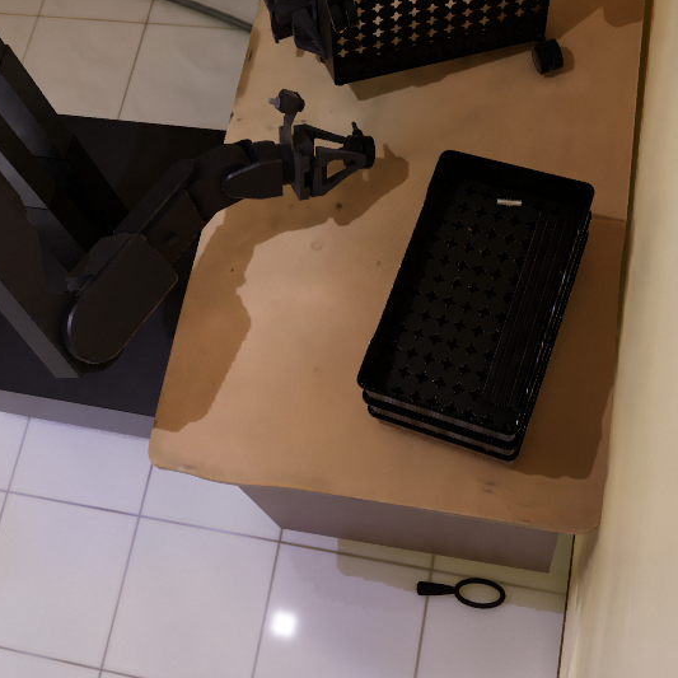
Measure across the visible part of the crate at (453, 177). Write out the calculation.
Real size: about 19.4 cm
Edge pixels: (400, 263), (556, 315)
Size in pixels = sqrt((556 - 400)^2 + (315 - 263)^2) = 164 px
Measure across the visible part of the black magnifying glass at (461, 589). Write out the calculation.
Real size: about 15.4 cm
Edge pixels: (419, 581), (504, 598)
Size in pixels = sqrt((504 - 419)^2 + (598 - 581)^2) = 87 px
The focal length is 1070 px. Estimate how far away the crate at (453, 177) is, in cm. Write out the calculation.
Depth = focal length * real size / size in pixels = 1070 * 19.4 / 164 = 126.6 cm
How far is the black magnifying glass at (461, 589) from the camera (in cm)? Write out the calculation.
Depth = focal length * real size / size in pixels = 1070 * 15.4 / 87 = 189.4 cm
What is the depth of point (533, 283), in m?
1.297
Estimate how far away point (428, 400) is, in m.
1.333
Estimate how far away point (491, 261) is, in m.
1.330
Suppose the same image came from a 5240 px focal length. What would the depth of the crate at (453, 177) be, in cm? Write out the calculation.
Depth = focal length * real size / size in pixels = 5240 * 19.4 / 164 = 619.9 cm
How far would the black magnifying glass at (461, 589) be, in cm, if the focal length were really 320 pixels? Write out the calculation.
Depth = focal length * real size / size in pixels = 320 * 15.4 / 87 = 56.6 cm
